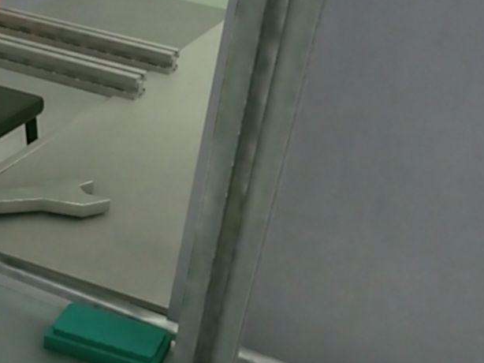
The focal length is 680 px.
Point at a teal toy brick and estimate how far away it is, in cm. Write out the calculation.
Pixel: (76, 323)
Opposite edges: (53, 322), (165, 358)
Span in the image = sqrt((165 - 53)^2 + (358 - 322)^2) = 118 px
Real span ≈ 6.3 cm
Depth = focal length * real span / span in the image = 680 * 6.3 / 118 = 36.3 cm
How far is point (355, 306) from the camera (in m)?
0.35
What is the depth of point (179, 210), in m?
0.54
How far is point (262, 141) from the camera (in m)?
0.28
